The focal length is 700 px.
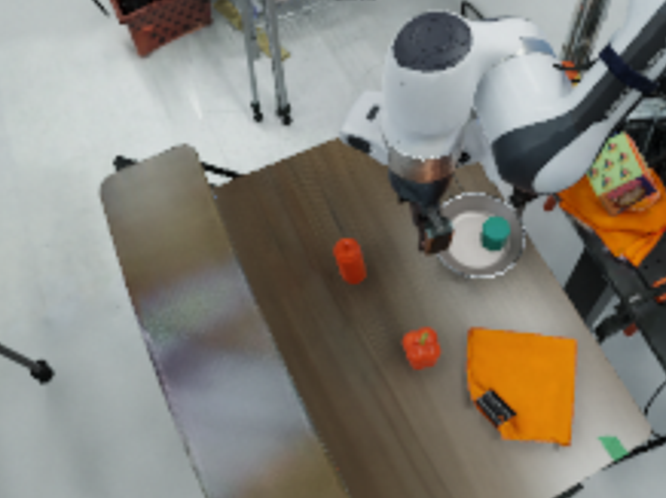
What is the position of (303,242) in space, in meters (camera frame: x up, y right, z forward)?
(0.009, -0.042, 1.030)

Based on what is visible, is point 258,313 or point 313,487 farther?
point 258,313

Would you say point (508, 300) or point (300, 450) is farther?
point (508, 300)

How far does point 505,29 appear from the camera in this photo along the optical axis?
0.617 metres

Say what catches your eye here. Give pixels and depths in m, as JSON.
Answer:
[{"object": "bar clamp", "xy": [603, 334], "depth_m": 0.995}, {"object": "orange folded cloth", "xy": [502, 365], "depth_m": 0.909}]

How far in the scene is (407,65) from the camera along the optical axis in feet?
1.920

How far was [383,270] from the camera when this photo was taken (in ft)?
3.287

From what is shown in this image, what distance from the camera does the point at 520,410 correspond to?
0.880 meters

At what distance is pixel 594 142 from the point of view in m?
0.579

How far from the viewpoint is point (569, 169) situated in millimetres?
591

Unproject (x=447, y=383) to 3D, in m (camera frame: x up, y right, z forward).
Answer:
(-0.181, 0.149, 0.924)

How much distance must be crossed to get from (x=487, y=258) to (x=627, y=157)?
24.8 centimetres

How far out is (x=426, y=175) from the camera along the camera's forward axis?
2.332ft

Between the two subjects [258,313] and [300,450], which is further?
[258,313]

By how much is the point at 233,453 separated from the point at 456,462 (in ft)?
0.954

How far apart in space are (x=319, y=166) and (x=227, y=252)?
0.263 metres

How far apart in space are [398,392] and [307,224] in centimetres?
28.3

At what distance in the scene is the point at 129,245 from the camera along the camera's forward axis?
903mm
